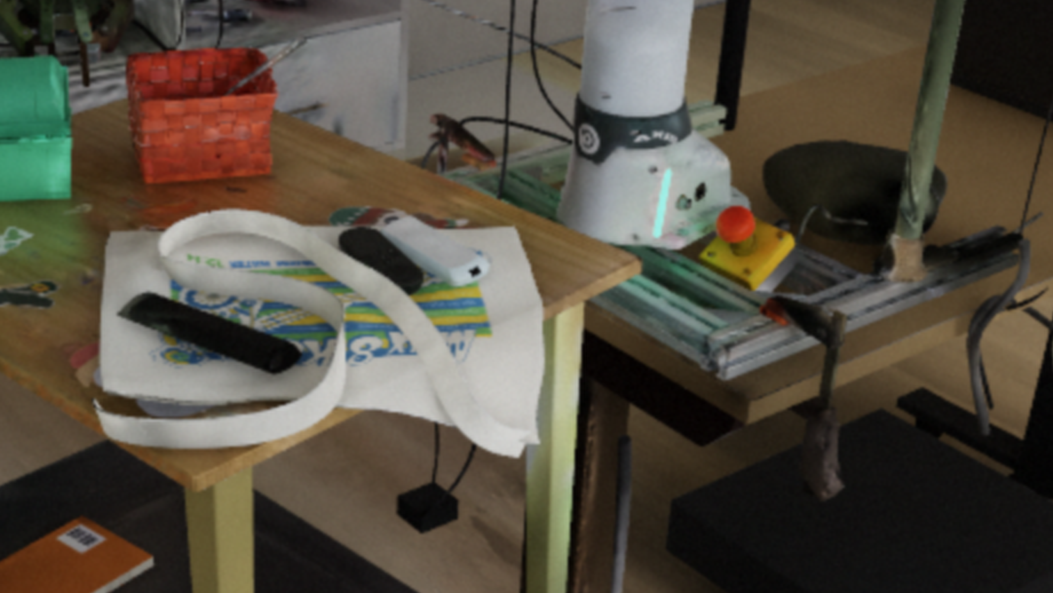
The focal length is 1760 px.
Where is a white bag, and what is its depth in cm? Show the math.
Pixel: (294, 287)
Opposite edges: (100, 326), (541, 338)
Size in pixels = sqrt((541 - 100)**2 + (338 - 326)**2) = 441 px
Actual size ~ 34.3 cm
Depth = focal length * actual size / size in pixels = 1760 * 34.3 / 441 = 136.9 cm
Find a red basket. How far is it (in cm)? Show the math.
Pixel: (200, 120)
Opposite edges: (128, 119), (272, 109)
Size in pixels = sqrt((272 - 128)**2 + (119 - 109)**2) = 144 px
Actual size ~ 13.1 cm
Depth = focal length * actual size / size in pixels = 1760 * 13.1 / 144 = 160.1 cm
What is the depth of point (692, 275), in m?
1.882
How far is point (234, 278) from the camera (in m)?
1.414
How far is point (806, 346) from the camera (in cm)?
182.5
